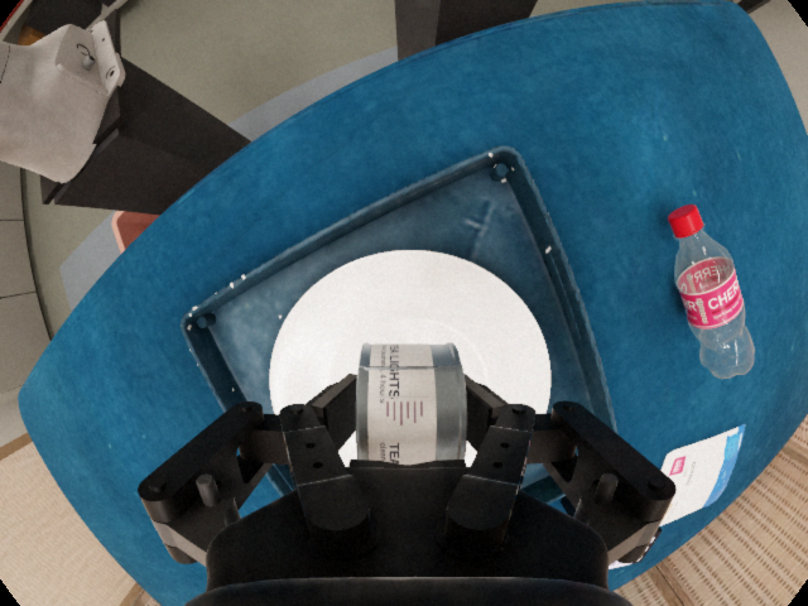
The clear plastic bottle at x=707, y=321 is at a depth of 200 mm.
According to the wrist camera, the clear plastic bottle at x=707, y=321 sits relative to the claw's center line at 17 mm up.
